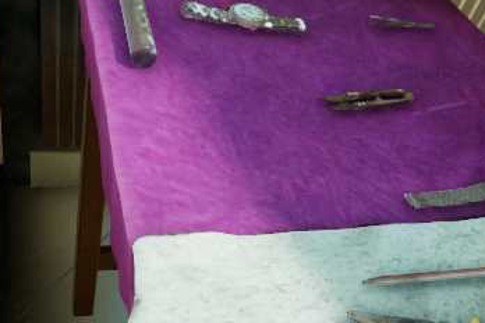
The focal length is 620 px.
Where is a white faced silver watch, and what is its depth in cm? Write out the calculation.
Position in the image: (269, 22)
Edge pixels: (184, 3), (305, 27)
Size in pixels = √((305 - 184)² + (27 - 3)²) = 123 px
True size ≈ 12.3 cm
Depth = focal length · true size / size in pixels = 620 · 12.3 / 123 = 62.0 cm
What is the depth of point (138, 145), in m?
0.472
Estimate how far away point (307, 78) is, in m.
0.576
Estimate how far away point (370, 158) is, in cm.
50.7
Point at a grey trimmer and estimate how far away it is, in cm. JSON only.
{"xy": [147, 48], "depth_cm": 52.7}
